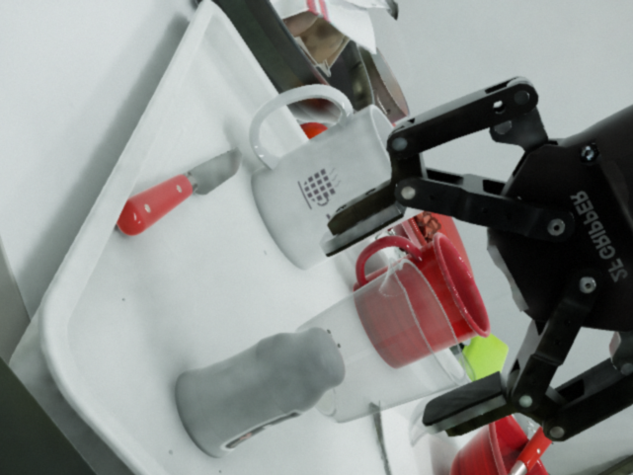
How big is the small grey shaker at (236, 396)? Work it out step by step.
Physical span ≈ 7.7 cm
Opposite edges: (182, 424), (338, 346)
Span in the image = √((338 − 182)² + (424 − 346)²) = 174 px
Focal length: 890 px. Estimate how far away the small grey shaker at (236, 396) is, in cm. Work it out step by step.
Distance from the camera = focal length × physical span / span in the image = 890 × 7.7 / 174 = 39.4 cm
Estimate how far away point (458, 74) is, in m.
1.264
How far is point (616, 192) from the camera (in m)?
0.321
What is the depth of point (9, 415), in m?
0.222
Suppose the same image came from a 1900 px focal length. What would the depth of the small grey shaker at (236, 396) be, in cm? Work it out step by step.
Distance from the camera = focal length × physical span / span in the image = 1900 × 7.7 / 174 = 84.1 cm
